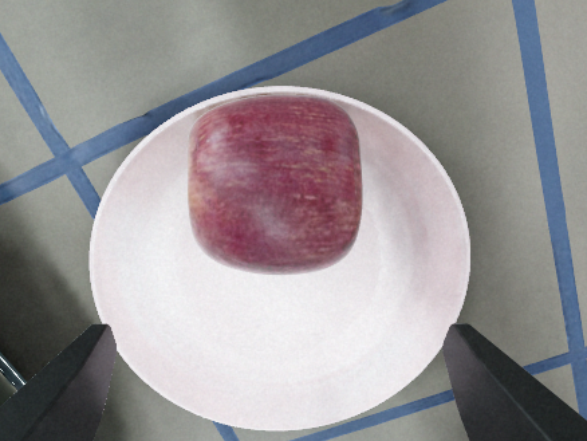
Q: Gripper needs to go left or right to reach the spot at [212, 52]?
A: I'm going with left.
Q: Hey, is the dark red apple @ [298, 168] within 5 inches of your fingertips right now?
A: Yes.
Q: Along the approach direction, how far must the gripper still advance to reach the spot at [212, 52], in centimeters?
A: Approx. 14 centimeters.
